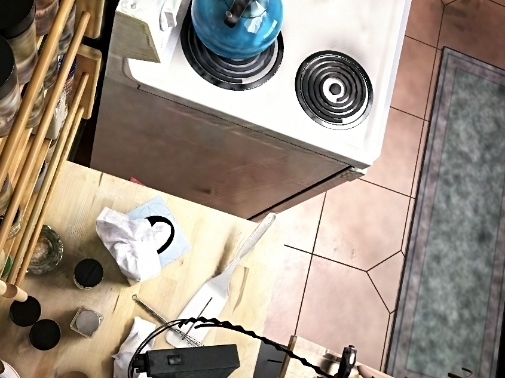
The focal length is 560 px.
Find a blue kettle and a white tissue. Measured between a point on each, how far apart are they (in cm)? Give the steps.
Blue kettle: pixel (226, 31), depth: about 113.1 cm
White tissue: pixel (140, 243), depth: about 95.4 cm
Gap across the image: about 43.8 cm
Depth gap = 113.1 - 95.4 = 17.7 cm
Straight-line distance = sqrt(gap across the image^2 + depth gap^2) = sqrt(43.8^2 + 17.7^2) = 47.2 cm
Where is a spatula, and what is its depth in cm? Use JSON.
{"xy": [219, 296], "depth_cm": 110.4}
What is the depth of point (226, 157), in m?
1.46
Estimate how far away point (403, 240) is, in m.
2.27
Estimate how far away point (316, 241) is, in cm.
218.3
